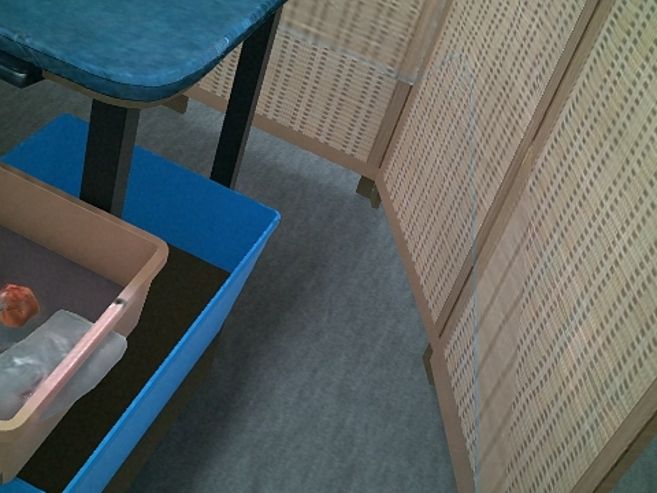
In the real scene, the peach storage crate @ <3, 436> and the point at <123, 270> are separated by 30.0 cm, point to point.
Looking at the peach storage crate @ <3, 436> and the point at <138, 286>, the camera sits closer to the peach storage crate @ <3, 436>.
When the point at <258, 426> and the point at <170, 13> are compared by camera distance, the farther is the point at <258, 426>.
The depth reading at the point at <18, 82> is 81.9 cm.
